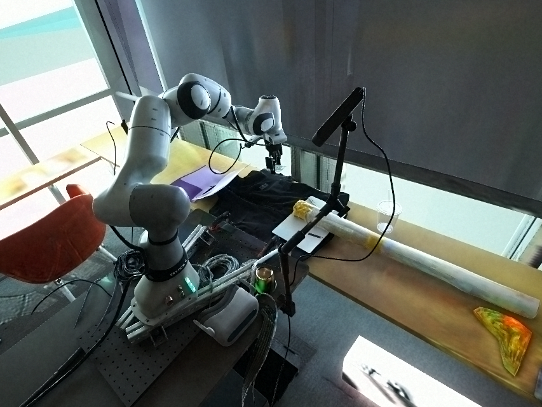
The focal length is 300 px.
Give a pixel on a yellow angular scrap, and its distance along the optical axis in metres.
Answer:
(508, 341), 0.896 metres

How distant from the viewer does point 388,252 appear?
1.120 meters

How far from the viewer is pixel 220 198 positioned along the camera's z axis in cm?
148.4

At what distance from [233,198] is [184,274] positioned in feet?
2.163

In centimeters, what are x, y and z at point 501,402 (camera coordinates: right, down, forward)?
(100.7, 87.4, 138.0)

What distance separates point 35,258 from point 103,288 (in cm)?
101.3

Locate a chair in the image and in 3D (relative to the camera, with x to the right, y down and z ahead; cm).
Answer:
(54, 255), at (-130.0, 31.0, 171.6)

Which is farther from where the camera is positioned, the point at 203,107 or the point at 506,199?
the point at 506,199

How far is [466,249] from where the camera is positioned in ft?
3.839

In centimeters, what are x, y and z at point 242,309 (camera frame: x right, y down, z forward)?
(-8.2, 29.8, 83.9)

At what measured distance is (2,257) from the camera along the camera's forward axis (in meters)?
1.555

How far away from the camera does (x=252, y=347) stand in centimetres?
153.8

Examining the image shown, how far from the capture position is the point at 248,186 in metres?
1.561

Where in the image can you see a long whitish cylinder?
[520, 302]

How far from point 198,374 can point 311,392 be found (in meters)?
0.887

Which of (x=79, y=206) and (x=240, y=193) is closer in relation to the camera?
(x=240, y=193)

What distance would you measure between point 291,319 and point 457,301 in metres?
0.953

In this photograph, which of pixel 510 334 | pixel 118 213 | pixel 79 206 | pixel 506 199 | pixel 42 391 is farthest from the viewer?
pixel 79 206

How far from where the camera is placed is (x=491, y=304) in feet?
3.263

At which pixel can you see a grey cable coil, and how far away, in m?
(202, 268), 1.026 m

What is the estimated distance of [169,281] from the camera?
2.786ft
